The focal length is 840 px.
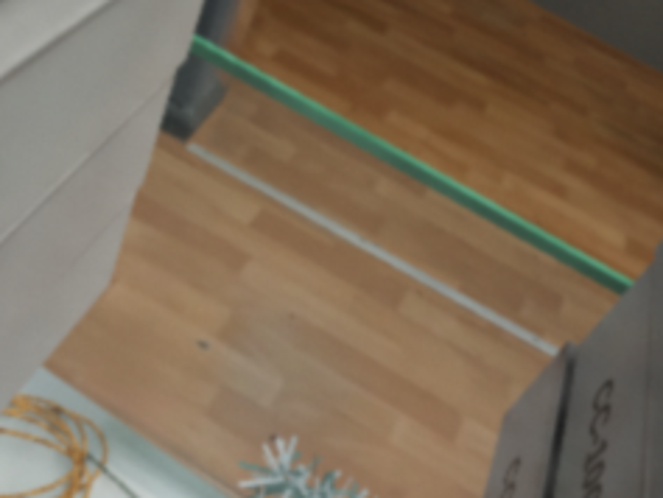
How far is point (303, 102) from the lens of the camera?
179 millimetres

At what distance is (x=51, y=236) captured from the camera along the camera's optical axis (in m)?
0.08

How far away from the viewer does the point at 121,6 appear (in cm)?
7.0

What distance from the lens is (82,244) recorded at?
0.10m

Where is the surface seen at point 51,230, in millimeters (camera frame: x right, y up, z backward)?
(-28, 2, -82)

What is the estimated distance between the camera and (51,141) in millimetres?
69

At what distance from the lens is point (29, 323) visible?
0.306ft

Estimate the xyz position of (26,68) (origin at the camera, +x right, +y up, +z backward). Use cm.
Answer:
(-2.2, 1.3, -5.8)

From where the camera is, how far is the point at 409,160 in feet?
0.58

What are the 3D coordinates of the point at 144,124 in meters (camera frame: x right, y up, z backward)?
(-0.022, 0.015, -0.096)

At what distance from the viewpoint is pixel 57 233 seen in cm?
8.5

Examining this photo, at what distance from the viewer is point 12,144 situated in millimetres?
62
